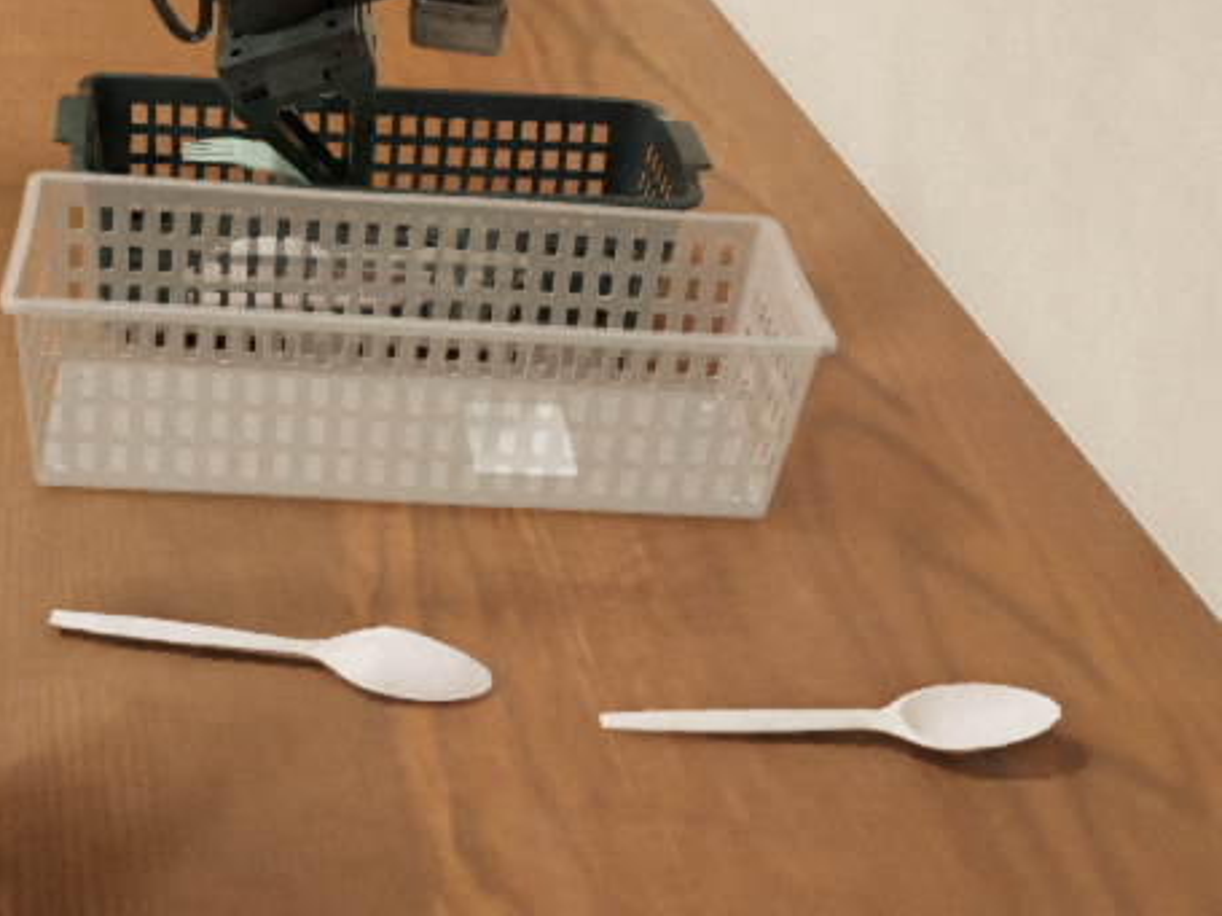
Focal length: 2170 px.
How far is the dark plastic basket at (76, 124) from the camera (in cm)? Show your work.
Actual span ≈ 30.8 cm
Edge pixels: (54, 118), (708, 157)
Span in pixels = √((708 - 54)² + (157 - 118)²) = 655 px
Depth = focal length × actual span / span in pixels = 2170 × 30.8 / 655 = 102.0 cm
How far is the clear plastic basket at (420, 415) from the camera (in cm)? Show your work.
Actual span ≈ 32.2 cm
Edge pixels: (16, 326), (813, 368)
Span in pixels = √((813 - 16)² + (368 - 326)²) = 798 px
Depth = focal length × actual span / span in pixels = 2170 × 32.2 / 798 = 87.6 cm
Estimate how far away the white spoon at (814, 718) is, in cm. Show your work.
Actual span ≈ 16.8 cm
Edge pixels: (602, 718), (1060, 718)
Span in pixels = 1060 - 602 = 458 px
Depth = focal length × actual span / span in pixels = 2170 × 16.8 / 458 = 79.6 cm
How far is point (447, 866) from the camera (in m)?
0.731
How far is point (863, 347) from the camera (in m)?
1.073
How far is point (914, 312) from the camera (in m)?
1.110
